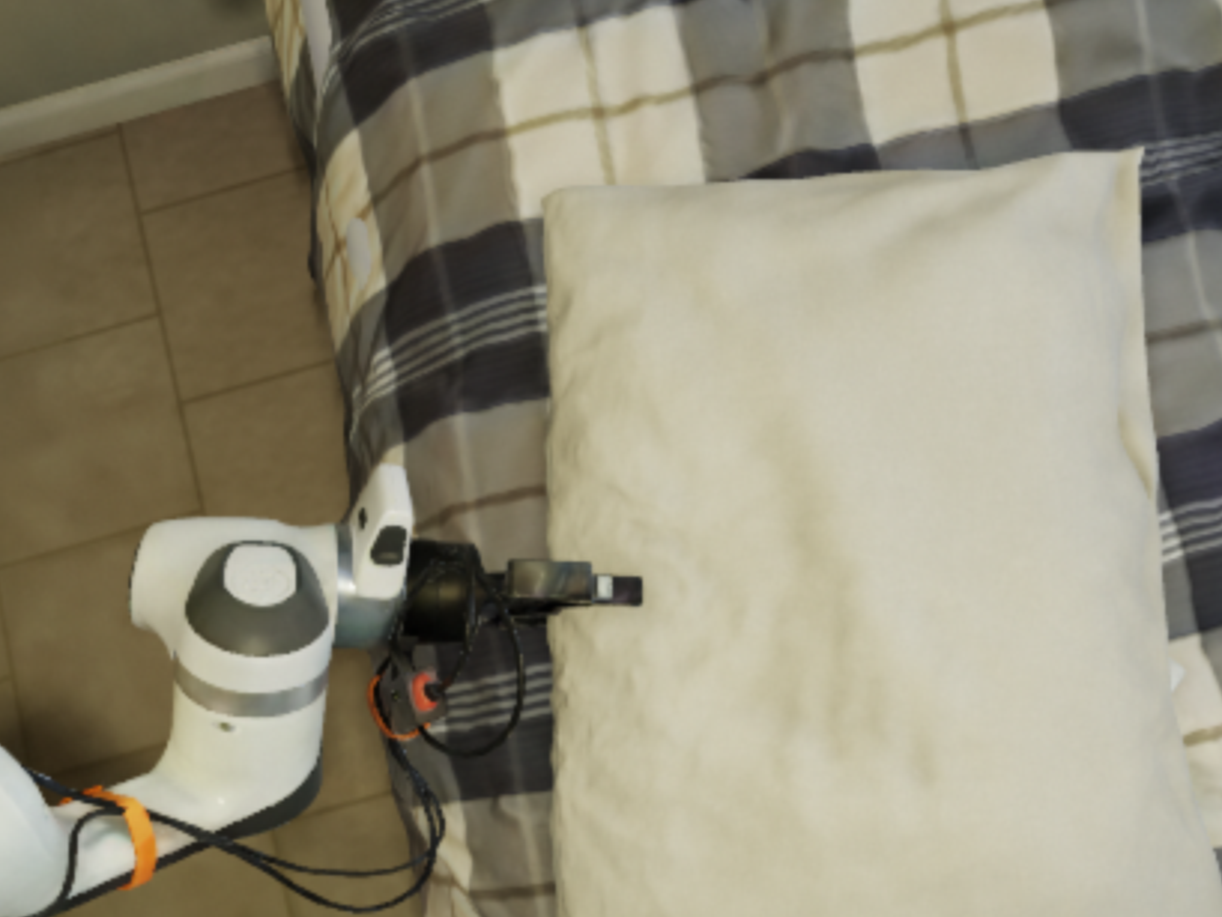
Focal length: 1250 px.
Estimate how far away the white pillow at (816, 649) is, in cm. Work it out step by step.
Actual size ~ 43.6 cm
Endpoints: (553, 668), (1165, 626)
Size in pixels = sqrt((1165 - 553)**2 + (668 - 626)**2) = 613 px
Depth = focal length * actual size / size in pixels = 1250 * 43.6 / 613 = 88.9 cm
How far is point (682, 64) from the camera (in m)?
1.041
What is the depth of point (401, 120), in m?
1.090
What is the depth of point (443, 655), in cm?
103.9
